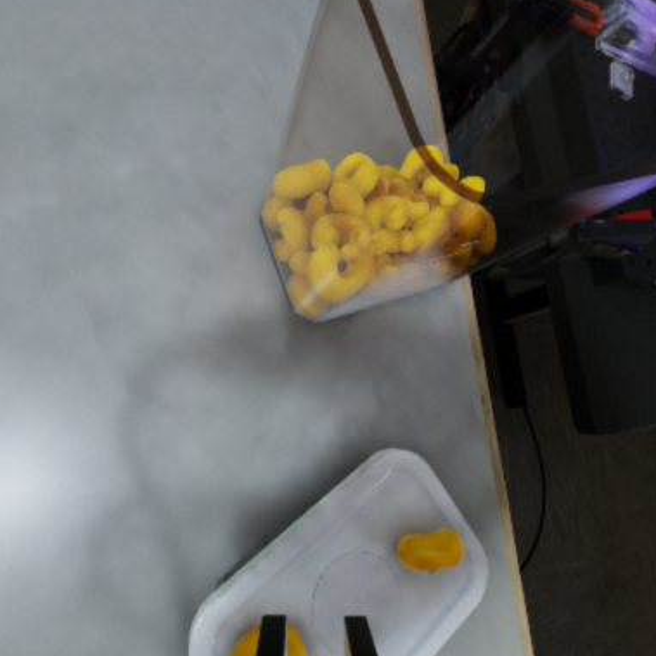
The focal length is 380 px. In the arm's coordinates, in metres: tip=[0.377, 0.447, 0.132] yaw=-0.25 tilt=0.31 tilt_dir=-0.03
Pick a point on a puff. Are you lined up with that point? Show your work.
Puff: pixel (428, 554)
Spot straight below the gripper: (264, 562)
Gap right in the picture ≈ 0.080 m
Gap up in the picture ≈ 0.003 m
Picture right, in the arm's axes = (cos(yaw), sin(yaw)) = (cos(-0.25), sin(-0.25)) = (0.969, -0.247)
Picture up, in the arm's axes = (-sin(yaw), cos(yaw)) = (0.247, 0.969)
Move = gap right · picture right + gap up · picture up = 0.080 · (0.969, -0.247) + 0.003 · (0.247, 0.969) = (0.078, -0.017) m
Target = tip + move = (0.377, 0.447) + (0.078, -0.017) = (0.455, 0.430) m
Length of the move = √(0.078² + (-0.017)²) = 0.080 m
Lined up (within 0.02 m)? 0.080 ≥ 0.02, so no
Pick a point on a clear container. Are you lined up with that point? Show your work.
Clear container: pixel (530, 99)
Spot straight below the gripper: (264, 562)
Gap right in the picture ≈ 0.138 m
Gap up in the picture ≈ 0.249 m
Picture right, in the arm's axes = (cos(yaw), sin(yaw)) = (cos(-0.25), sin(-0.25)) = (0.969, -0.247)
Picture up, in the arm's axes = (-sin(yaw), cos(yaw)) = (0.247, 0.969)
Move = gap right · picture right + gap up · picture up = 0.138 · (0.969, -0.247) + 0.249 · (0.247, 0.969) = (0.195, 0.207) m
Target = tip + move = (0.377, 0.447) + (0.195, 0.207) = (0.572, 0.654) m
Length of the move = √(0.195² + 0.207²) = 0.284 m
Lined up (within 0.02 m)? 0.284 ≥ 0.02, so no
